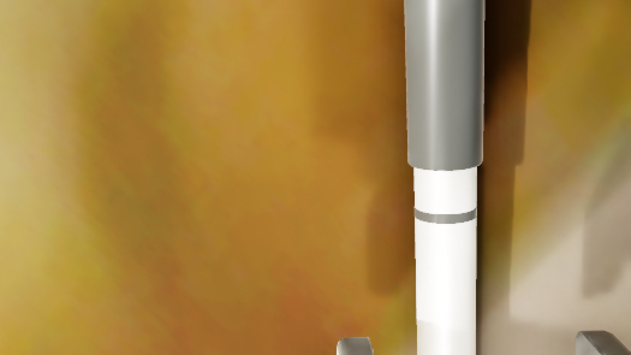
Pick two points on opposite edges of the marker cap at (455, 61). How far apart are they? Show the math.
Physical span ≈ 1.5 cm
Edges: (406, 61), (484, 61)
Span in the image = 484 - 406 = 78 px
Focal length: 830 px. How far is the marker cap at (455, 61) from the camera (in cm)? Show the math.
Distance = focal length * physical span / span in the image = 830 * 1.5 / 78 = 16.0 cm
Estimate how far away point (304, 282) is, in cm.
18.6
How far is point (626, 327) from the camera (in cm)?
18.2
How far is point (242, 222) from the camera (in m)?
0.184
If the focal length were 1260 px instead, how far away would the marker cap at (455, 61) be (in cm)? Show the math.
Distance = focal length * physical span / span in the image = 1260 * 1.5 / 78 = 24.2 cm
